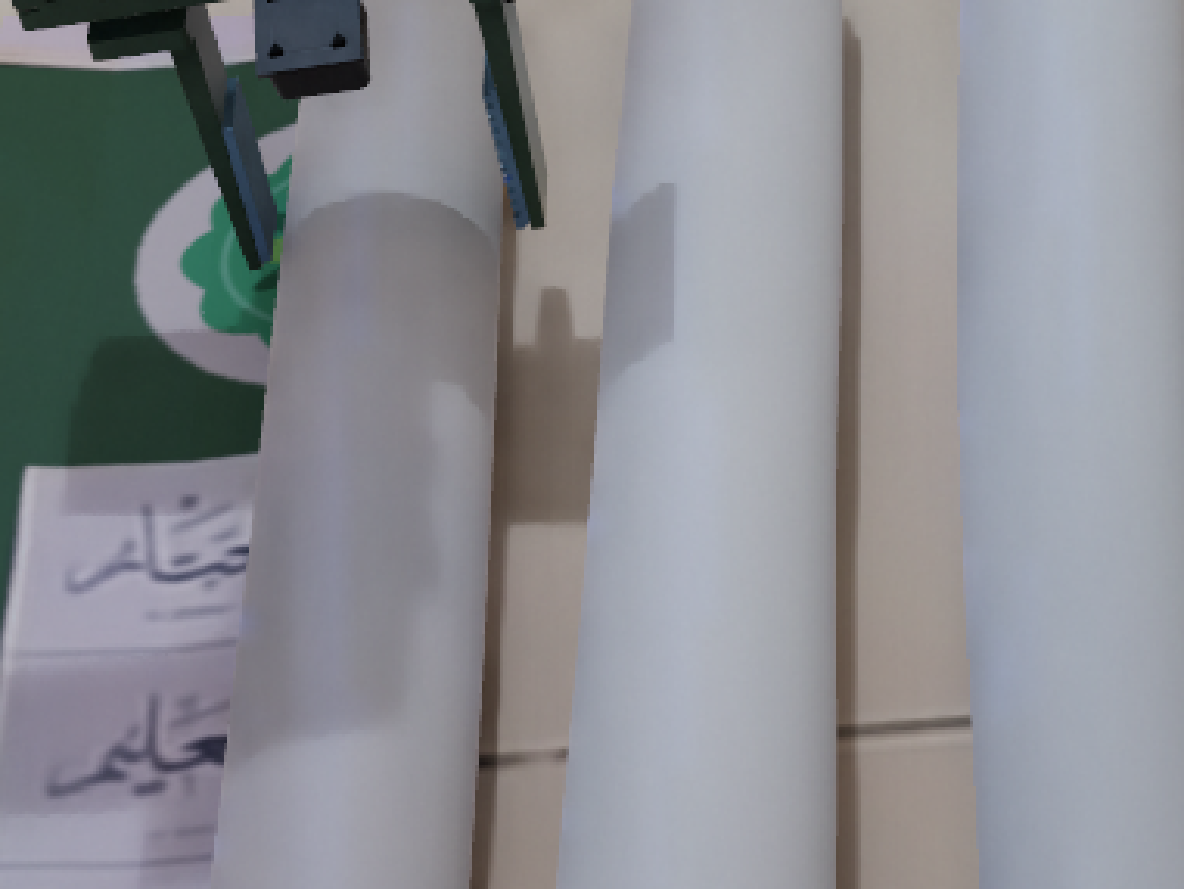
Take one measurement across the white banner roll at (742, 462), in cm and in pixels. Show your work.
Physical size ≈ 6.0 cm
Opposite edges: (593, 461), (835, 463)
Size in pixels = sqrt((835 - 593)^2 + (463 - 461)^2) = 242 px
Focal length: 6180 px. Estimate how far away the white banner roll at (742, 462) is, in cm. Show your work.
Distance = focal length * physical size / size in pixels = 6180 * 6.0 / 242 = 153.2 cm
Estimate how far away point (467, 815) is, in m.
1.450
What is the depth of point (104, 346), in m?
1.635
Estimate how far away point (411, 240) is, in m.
1.600
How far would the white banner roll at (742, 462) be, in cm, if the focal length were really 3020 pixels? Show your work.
Distance = focal length * physical size / size in pixels = 3020 * 6.0 / 242 = 74.9 cm
